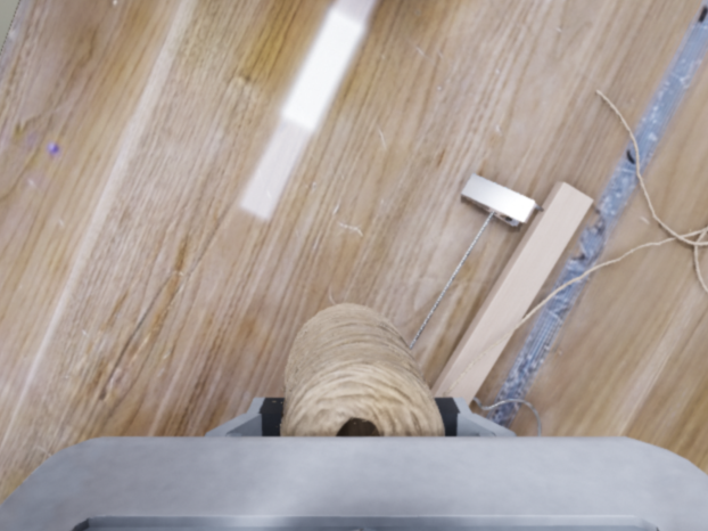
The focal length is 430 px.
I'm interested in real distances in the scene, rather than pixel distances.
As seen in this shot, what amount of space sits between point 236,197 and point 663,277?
34.0 cm

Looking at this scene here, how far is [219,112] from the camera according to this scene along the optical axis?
0.32 metres

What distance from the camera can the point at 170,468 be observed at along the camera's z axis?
5.12 inches

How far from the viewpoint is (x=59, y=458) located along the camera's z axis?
0.14 meters

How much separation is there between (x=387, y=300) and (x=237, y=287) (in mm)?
120

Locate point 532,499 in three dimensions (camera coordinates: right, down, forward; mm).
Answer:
(48, 62, 119)

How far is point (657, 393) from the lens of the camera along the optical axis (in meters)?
0.36

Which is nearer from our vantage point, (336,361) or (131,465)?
(131,465)

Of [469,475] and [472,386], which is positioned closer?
[469,475]

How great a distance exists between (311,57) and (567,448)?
11.49 inches

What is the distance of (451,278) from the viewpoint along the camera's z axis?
32.6 centimetres

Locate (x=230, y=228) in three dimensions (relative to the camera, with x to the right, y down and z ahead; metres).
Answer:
(-0.097, -0.029, 0.333)

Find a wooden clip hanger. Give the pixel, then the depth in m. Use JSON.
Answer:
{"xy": [565, 207], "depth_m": 0.318}

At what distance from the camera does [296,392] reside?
0.17 meters

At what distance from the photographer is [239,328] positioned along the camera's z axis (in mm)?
346

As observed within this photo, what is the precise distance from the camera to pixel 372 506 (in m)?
0.12

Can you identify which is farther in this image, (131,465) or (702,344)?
(702,344)

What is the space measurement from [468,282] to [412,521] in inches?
9.66
